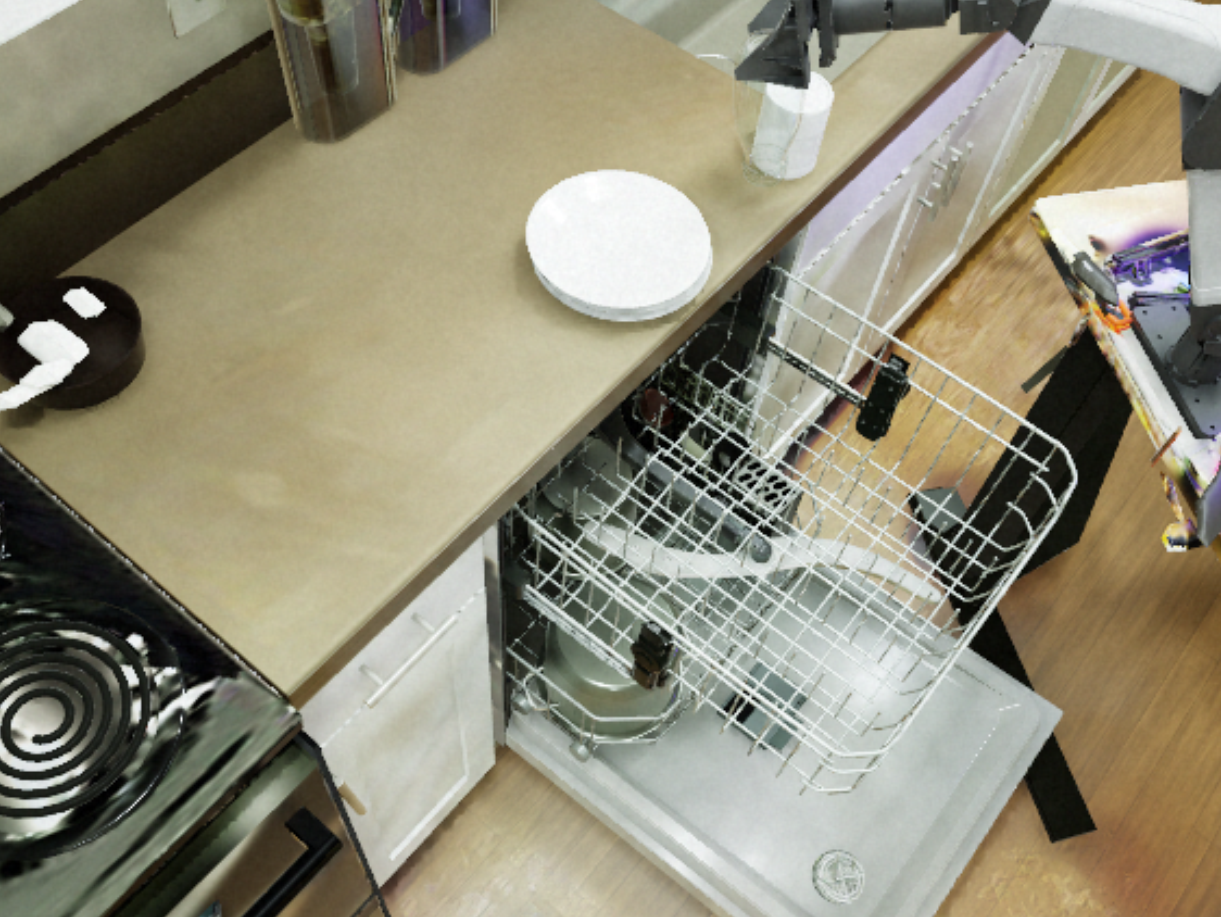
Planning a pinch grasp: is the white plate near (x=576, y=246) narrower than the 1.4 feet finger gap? Yes
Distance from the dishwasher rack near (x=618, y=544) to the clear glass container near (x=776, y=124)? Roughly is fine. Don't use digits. Two feet
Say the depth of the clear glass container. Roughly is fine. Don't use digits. Four feet
